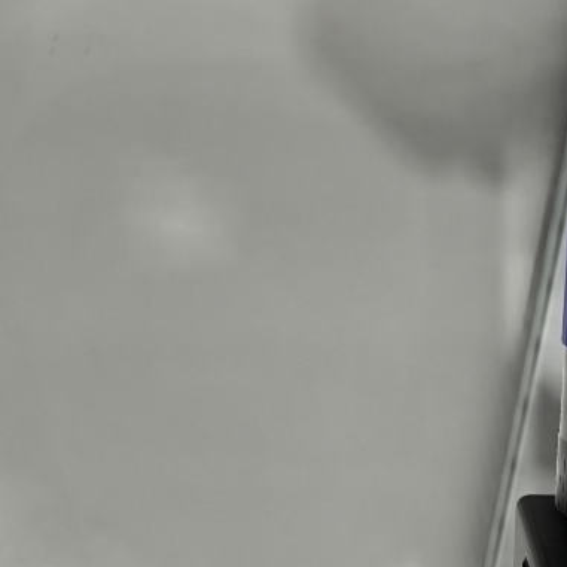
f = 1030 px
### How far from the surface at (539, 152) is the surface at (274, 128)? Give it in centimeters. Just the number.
6.2

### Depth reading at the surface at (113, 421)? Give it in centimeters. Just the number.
26.0

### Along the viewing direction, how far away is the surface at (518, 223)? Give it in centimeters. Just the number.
24.1

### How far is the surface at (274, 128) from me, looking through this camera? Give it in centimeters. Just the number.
24.3

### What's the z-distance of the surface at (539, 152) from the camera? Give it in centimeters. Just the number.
23.8

